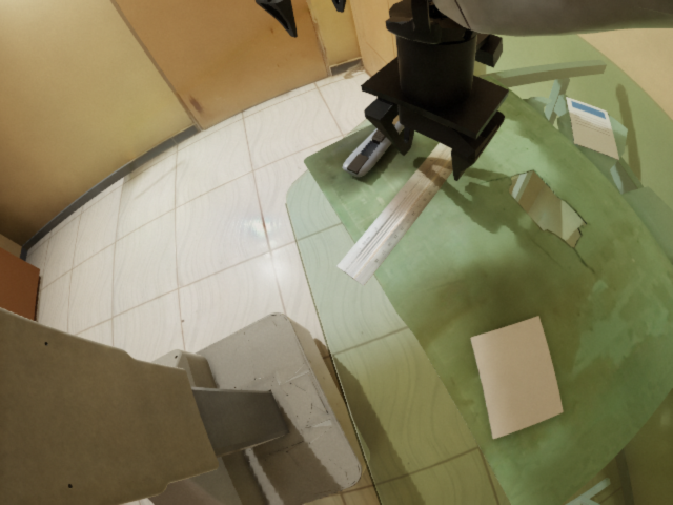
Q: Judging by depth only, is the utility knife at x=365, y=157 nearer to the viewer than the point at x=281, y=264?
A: Yes
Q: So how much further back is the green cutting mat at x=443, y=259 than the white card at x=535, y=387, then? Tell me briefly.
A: My estimate is 6.6 cm.
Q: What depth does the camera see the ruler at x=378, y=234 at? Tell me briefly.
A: Somewhere near 28.8 cm.
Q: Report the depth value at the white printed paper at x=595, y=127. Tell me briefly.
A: I'd estimate 29.1 cm.
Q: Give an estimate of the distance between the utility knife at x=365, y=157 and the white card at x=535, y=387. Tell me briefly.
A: Looks like 27.5 cm.
